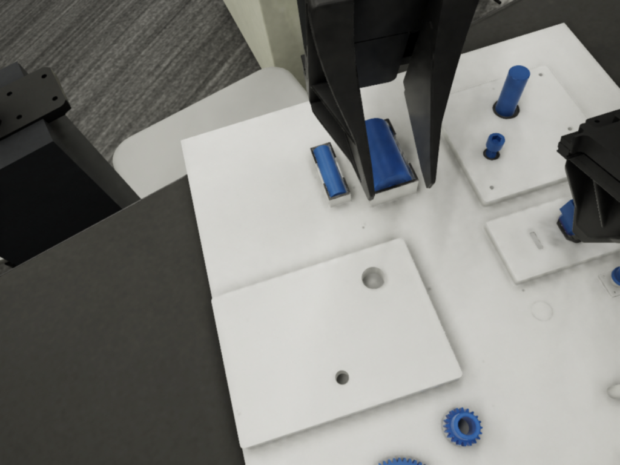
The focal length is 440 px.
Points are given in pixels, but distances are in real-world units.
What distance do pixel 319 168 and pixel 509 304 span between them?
0.18 metres

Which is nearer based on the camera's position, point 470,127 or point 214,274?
point 214,274

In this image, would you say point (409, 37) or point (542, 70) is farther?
point (542, 70)

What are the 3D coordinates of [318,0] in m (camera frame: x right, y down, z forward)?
(0.004, -0.105, 0.201)

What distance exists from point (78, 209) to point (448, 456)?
473mm

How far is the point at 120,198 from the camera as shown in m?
0.60

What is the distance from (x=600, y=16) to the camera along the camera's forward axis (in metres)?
0.43

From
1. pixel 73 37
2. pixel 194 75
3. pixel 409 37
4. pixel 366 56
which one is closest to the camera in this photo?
pixel 366 56

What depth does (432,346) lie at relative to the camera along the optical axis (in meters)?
0.30

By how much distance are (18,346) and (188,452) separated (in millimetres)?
166

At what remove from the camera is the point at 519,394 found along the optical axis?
290 mm

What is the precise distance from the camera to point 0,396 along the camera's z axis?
33.4cm

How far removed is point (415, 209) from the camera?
0.36m

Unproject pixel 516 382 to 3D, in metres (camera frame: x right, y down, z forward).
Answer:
(0.137, 0.099, 0.294)

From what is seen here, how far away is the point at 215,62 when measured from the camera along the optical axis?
152.1 cm

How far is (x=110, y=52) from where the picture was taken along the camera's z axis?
1601 mm

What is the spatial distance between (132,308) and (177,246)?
6.1cm
